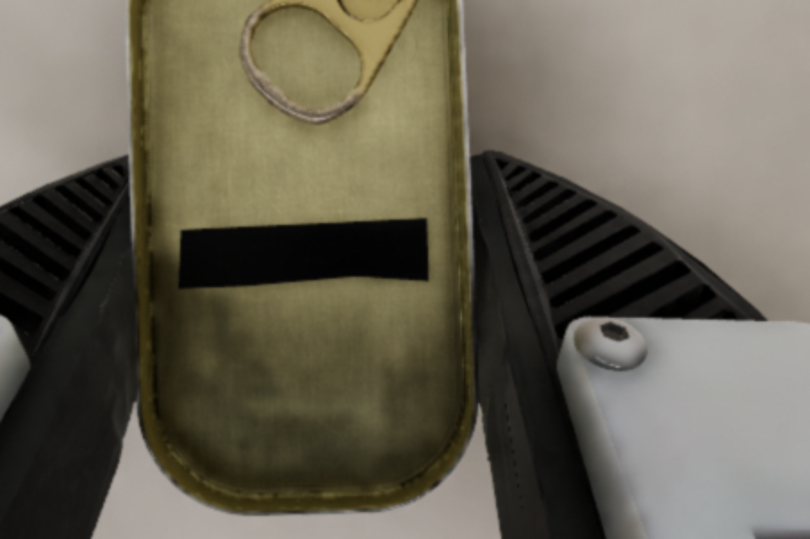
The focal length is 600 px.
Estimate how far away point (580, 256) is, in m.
0.10
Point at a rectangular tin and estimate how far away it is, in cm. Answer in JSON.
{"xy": [304, 391], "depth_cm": 10.0}
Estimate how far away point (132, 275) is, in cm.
9.8
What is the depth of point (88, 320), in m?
0.08
